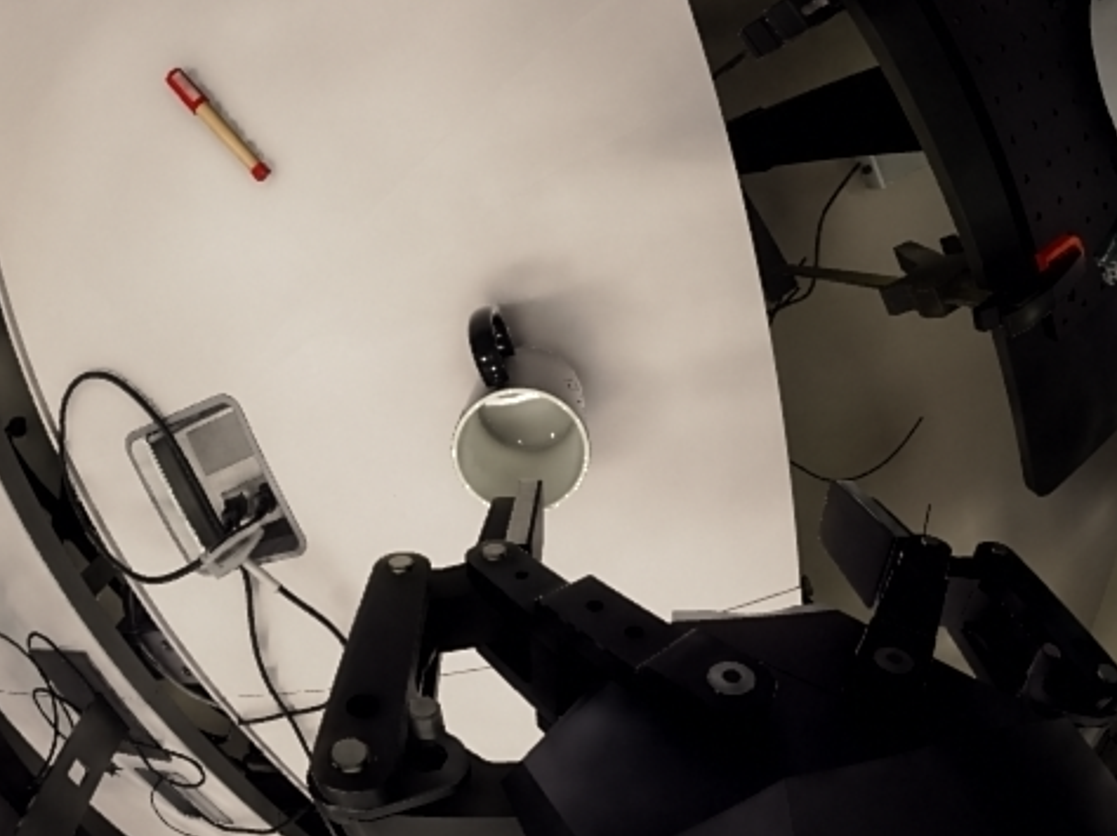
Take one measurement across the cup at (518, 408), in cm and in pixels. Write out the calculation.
Real span ≈ 6.9 cm
Opposite edges: (467, 402), (586, 418)
Span in pixels = √((586 − 467)² + (418 − 402)²) = 120 px
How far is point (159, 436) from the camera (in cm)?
39.8
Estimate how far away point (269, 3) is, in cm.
28.8
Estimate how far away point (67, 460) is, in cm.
39.8
